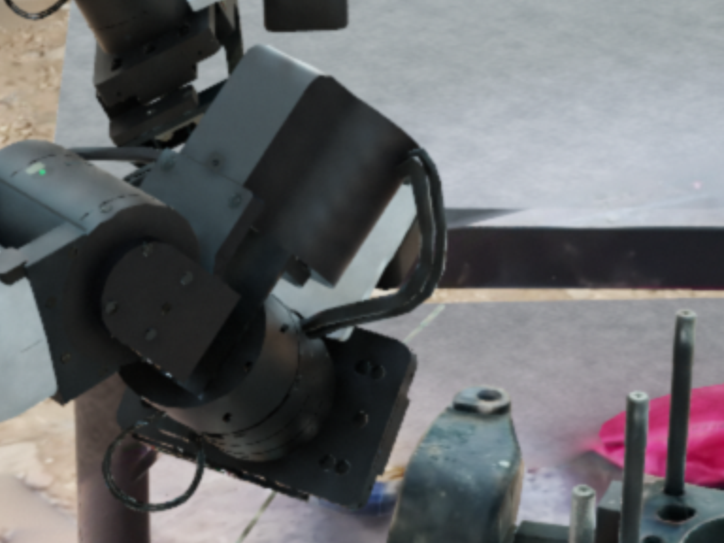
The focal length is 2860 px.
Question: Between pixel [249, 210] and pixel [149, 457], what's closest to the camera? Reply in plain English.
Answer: Pixel [249, 210] is nearer.

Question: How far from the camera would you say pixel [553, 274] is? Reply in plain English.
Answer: Estimated at 2.10 m.

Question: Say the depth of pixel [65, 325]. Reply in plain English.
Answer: Roughly 0.91 m from the viewpoint.

